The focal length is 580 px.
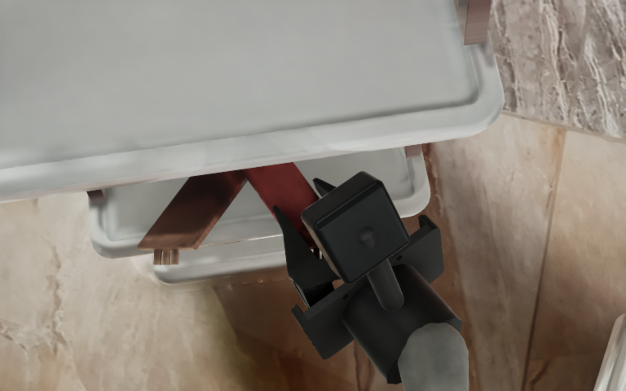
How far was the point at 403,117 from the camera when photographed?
27.4cm

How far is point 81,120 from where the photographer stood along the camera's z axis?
0.907ft

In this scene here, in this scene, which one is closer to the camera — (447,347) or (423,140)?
(423,140)

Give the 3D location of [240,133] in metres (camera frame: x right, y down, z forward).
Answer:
(-0.034, -0.029, 0.275)

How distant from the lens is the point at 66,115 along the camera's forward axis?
0.277 metres

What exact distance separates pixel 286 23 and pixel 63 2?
0.369ft

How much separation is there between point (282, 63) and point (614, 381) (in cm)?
48.5

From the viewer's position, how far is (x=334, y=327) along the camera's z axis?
0.360m

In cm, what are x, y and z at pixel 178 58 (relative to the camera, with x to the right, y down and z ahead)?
(-6.6, -6.7, 28.5)

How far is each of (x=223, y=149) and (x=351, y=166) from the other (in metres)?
0.205

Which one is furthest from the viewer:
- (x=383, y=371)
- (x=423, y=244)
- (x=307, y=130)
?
(x=423, y=244)

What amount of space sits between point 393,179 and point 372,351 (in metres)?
0.163

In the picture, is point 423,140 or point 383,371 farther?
point 383,371

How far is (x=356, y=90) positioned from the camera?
0.924ft

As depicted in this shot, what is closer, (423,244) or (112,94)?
(112,94)

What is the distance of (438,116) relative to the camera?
27.4 centimetres

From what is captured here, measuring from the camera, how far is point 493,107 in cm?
27.5

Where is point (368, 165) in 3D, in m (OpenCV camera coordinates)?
(0.044, -0.024, 0.461)

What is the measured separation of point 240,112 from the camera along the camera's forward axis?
0.278 meters

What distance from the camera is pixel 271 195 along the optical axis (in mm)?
428

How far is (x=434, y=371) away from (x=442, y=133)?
4.82 inches

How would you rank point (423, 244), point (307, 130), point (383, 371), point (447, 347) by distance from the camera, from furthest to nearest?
point (423, 244) → point (383, 371) → point (447, 347) → point (307, 130)

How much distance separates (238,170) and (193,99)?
0.509ft
